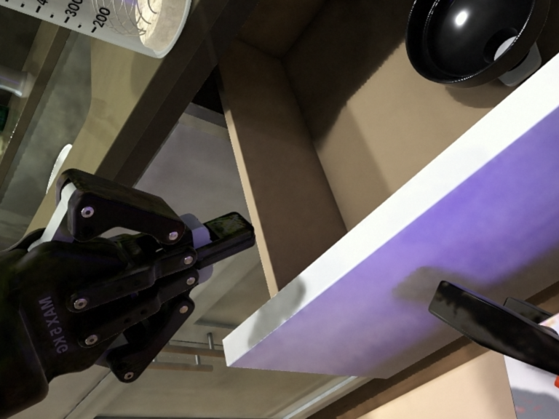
1. How much distance separates the camera from point <374, 280>?
A) 0.282 m
B) 0.193 m
A
2. Distance between point <437, 170> and point <325, 27> please
A) 0.131 m
B) 0.354 m
C) 0.216 m
B
3. From point <260, 61>, how far is point <515, 152>?
A) 0.390 m
B) 0.820 m
A
4. From the viewpoint of this shot, is point <437, 170> under 0.18 m away?
A) No
B) Yes
A
5. Say which is more distant from the camera: point <515, 152> or point <260, 61>.
A) point <260, 61>
B) point <515, 152>
A
6. does point <201, 324> sit further than 0.4 m away from the lens
A) Yes
B) No
A
